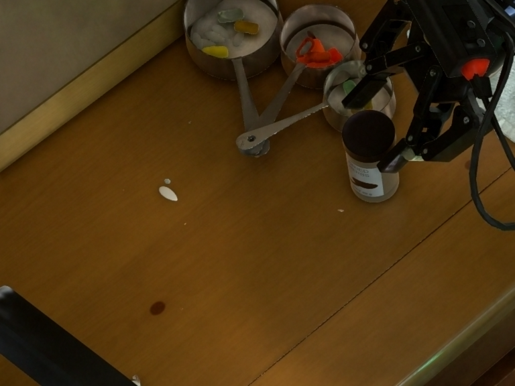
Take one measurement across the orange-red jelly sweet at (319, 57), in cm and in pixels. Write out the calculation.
True size ≈ 2.4 cm
Endpoints: (303, 57), (331, 57)
Size in pixels = 331 - 303 = 28 px
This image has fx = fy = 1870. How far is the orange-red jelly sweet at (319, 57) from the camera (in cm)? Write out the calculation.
Distance from the camera = focal length · true size / size in pixels = 1870 · 2.4 / 28 = 160.3 cm
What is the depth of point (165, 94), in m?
1.673
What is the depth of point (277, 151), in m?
1.633
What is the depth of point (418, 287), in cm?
155.8
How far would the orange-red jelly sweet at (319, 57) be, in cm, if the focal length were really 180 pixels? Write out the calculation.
Distance from the camera = focal length · true size / size in pixels = 180 · 2.4 / 28 = 15.4 cm
